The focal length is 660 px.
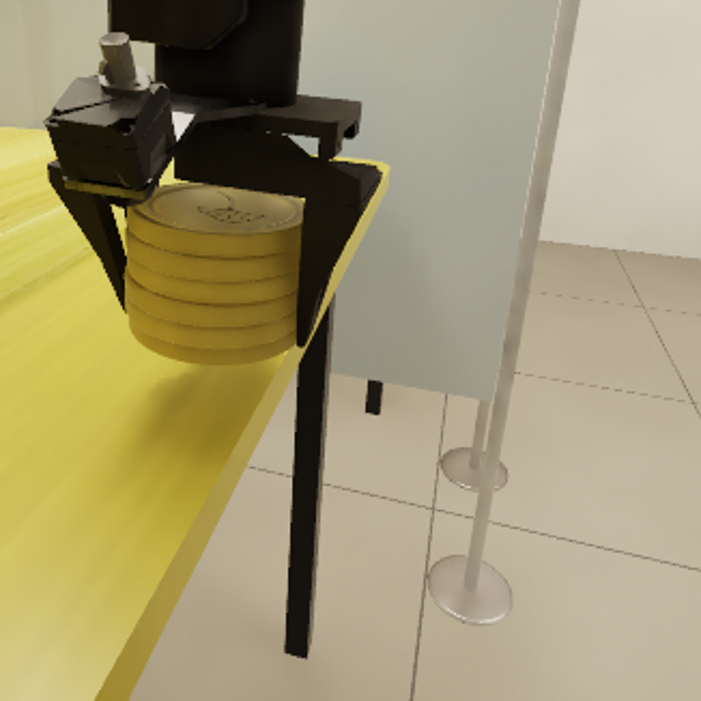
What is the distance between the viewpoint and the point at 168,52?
0.710ft

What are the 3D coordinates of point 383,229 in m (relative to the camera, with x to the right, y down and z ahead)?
(0.037, -0.170, 0.845)

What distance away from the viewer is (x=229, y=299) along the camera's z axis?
24.7cm

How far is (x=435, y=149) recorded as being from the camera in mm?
785

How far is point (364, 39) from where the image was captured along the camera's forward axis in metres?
0.73

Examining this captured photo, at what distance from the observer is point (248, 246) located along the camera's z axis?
24.0 centimetres

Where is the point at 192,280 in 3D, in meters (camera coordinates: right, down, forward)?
(-0.062, -0.030, 0.243)

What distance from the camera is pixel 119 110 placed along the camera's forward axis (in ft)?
0.50

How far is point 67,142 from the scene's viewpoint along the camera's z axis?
156 millimetres

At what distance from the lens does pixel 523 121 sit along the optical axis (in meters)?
0.75

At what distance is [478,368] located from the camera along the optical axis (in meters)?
0.92
